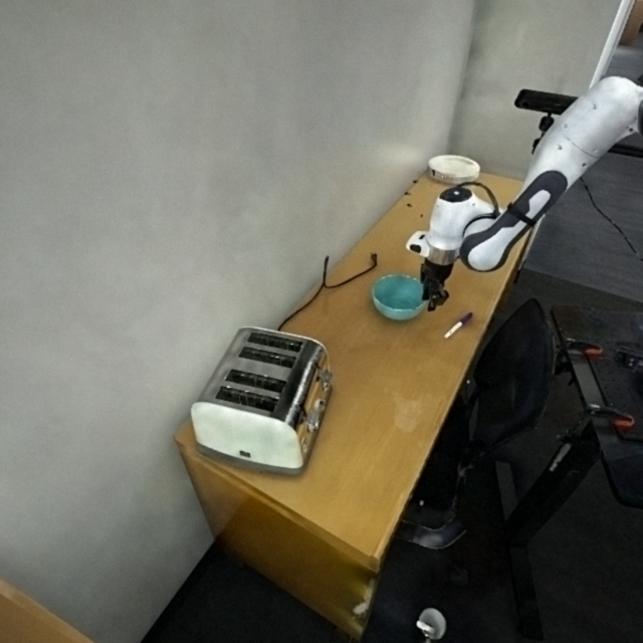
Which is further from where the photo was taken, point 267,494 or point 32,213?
point 267,494

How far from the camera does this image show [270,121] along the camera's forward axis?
1.025 m

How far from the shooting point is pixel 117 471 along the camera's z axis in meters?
0.981

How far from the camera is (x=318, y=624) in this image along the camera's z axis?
1.468 metres

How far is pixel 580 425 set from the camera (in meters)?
0.995

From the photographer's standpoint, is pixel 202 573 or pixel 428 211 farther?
pixel 428 211

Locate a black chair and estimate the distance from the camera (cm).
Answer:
[510, 371], 127.1 cm

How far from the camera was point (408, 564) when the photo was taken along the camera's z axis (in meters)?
1.604

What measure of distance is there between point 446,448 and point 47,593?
1.099 metres

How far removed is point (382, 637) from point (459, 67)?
2.407 metres

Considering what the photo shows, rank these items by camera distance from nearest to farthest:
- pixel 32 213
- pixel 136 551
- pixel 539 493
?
pixel 32 213
pixel 136 551
pixel 539 493

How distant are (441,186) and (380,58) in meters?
0.763

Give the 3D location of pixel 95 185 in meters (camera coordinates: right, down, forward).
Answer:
(-0.355, -0.214, 0.699)

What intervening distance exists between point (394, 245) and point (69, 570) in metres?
1.361

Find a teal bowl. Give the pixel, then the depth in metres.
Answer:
(395,299), 1.433 metres

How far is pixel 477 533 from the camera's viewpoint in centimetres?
168.1

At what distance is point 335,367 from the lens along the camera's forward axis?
122.9 centimetres

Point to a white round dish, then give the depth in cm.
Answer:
[442,167], 210.9 cm

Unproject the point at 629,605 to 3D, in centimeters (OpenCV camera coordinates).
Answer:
(104.5, 96.3, 150.9)

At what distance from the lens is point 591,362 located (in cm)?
109.7
